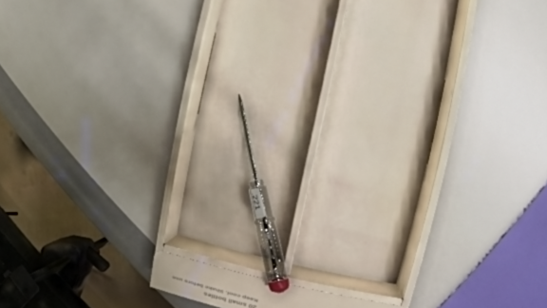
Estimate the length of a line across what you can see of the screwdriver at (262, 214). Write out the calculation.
Real span ≈ 12.8 cm
Opposite edges: (239, 112), (281, 292)
Span in the image = √((281 - 239)² + (292 - 112)²) = 185 px
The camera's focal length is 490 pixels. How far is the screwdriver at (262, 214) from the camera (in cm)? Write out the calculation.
Depth = focal length · real span / span in the image = 490 · 12.8 / 185 = 33.9 cm
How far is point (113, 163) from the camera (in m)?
0.361
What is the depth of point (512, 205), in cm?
34.2
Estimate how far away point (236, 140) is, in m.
0.354
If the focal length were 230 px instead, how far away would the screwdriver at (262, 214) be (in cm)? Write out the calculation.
Depth = focal length · real span / span in the image = 230 · 12.8 / 185 = 15.9 cm
